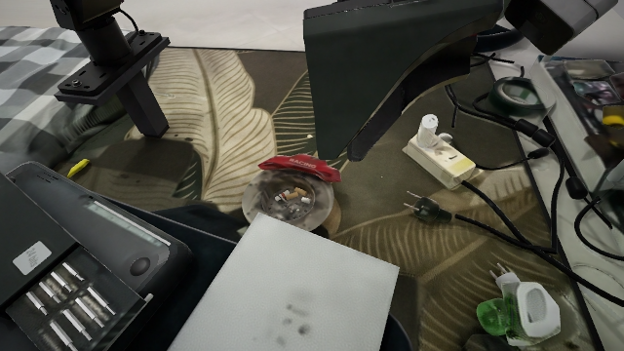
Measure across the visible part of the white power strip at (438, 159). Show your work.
Real span: about 6.4 cm
Endpoints: (429, 173), (449, 145)
Span in the image = sqrt((449 - 429)^2 + (173 - 145)^2) = 34 px
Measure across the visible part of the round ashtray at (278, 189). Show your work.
Real span: about 14.0 cm
Endpoints: (247, 185), (334, 196)
Span in the image = sqrt((334 - 247)^2 + (196 - 185)^2) = 88 px
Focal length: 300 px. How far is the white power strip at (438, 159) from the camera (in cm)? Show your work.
Depth = focal length * real span / span in the image = 300 * 6.4 / 34 = 56.5 cm
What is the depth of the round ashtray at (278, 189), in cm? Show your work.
Depth = focal length * real span / span in the image = 300 * 14.0 / 88 = 47.7 cm
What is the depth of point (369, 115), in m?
0.178
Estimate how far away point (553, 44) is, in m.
0.179
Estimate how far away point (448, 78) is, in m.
0.245
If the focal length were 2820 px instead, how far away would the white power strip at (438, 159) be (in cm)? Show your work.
Depth = focal length * real span / span in the image = 2820 * 6.4 / 34 = 530.8 cm
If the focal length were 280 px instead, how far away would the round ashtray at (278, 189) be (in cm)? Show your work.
Depth = focal length * real span / span in the image = 280 * 14.0 / 88 = 44.5 cm
